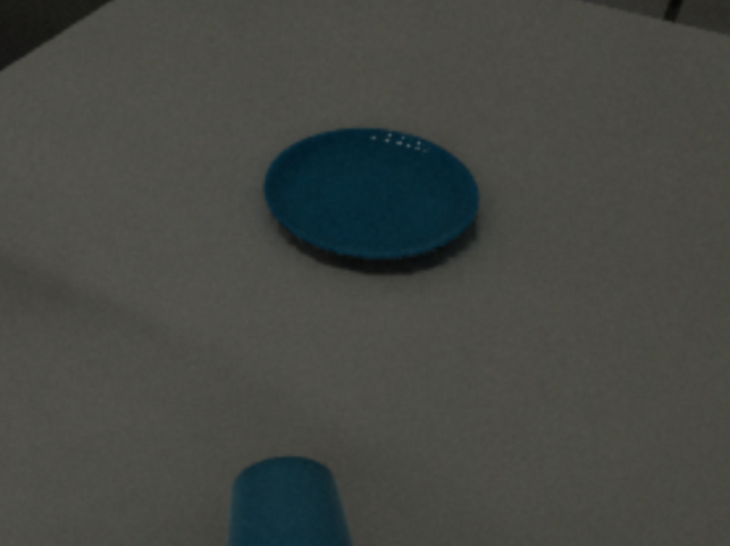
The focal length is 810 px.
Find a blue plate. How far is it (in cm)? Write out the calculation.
Position in the image: (397, 171)
Edges: (265, 194), (477, 194)
Apparent size = 477 − 265 = 212 px
True size ≈ 9.7 cm
Depth = focal length × true size ÷ apparent size = 810 × 9.7 ÷ 212 = 37.1 cm
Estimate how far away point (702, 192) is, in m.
0.390
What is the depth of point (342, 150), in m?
0.403
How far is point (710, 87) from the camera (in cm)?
45.3
